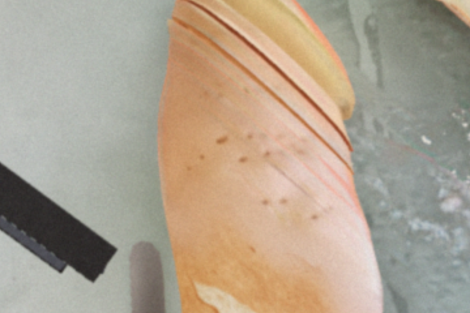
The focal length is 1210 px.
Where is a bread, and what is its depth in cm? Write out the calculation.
Location: (234, 114)
Edges: (168, 61), (368, 227)
Size in the image = sqrt((368 - 168)^2 + (227 - 61)^2) = 260 px
Real size ≈ 14.4 cm
Distance = focal length * real size / size in the image = 1210 * 14.4 / 260 = 67.0 cm
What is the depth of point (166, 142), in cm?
66.0
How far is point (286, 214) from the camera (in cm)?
61.5
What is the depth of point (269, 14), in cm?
68.2
